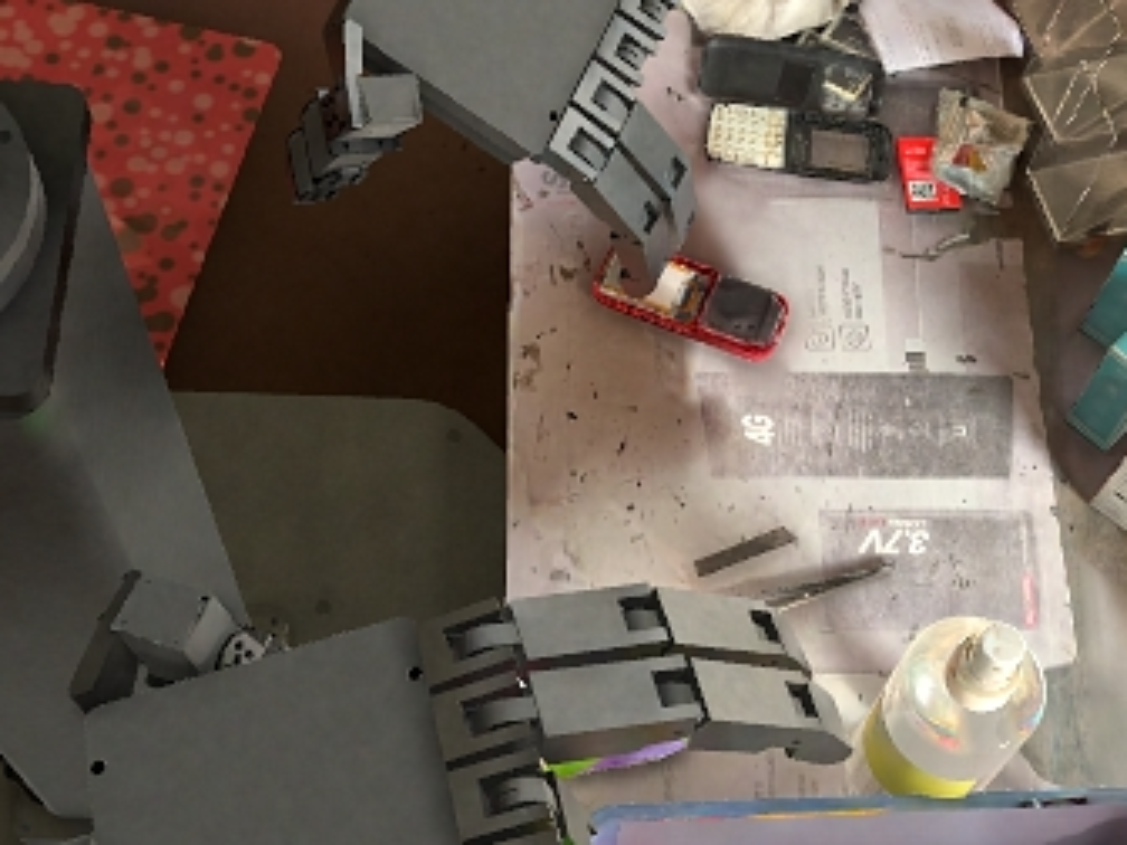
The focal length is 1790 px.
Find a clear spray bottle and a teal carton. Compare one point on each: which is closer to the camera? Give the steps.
Clear spray bottle: at (954, 736), depth ≈ 81.2 cm
Teal carton: at (1125, 393), depth ≈ 98.3 cm
Depths: 81.2 < 98.3
Closer to the camera: clear spray bottle
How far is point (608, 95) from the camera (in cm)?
92.3
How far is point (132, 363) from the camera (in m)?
0.88
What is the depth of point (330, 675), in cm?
61.4
